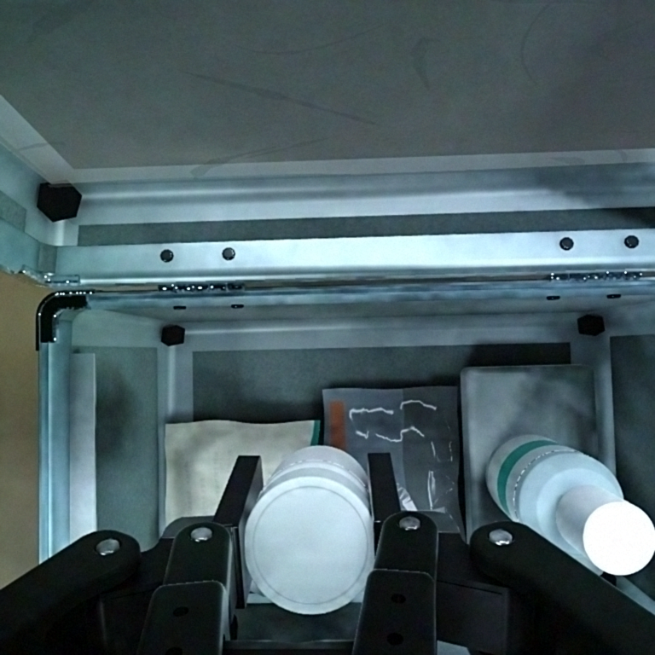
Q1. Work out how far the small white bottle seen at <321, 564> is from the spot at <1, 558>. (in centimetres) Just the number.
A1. 26.8

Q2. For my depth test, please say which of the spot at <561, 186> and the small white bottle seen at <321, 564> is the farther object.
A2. spot at <561, 186>

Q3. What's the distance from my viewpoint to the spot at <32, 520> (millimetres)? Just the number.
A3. 313

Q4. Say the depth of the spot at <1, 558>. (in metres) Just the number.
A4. 0.313

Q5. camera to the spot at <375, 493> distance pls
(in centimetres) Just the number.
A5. 13.7

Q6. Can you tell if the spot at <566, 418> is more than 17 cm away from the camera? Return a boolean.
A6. true

